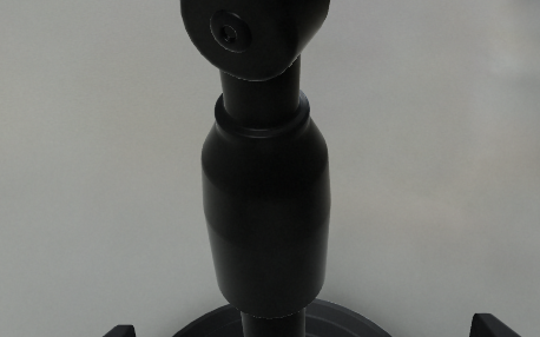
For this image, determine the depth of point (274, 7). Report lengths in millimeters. 74 mm
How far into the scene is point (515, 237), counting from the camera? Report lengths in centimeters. 27.0 cm
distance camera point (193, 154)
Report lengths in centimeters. 31.3 cm
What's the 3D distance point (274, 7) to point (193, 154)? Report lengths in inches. 9.6 in
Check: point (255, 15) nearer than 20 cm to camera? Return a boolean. true
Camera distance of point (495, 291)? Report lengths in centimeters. 25.2 cm
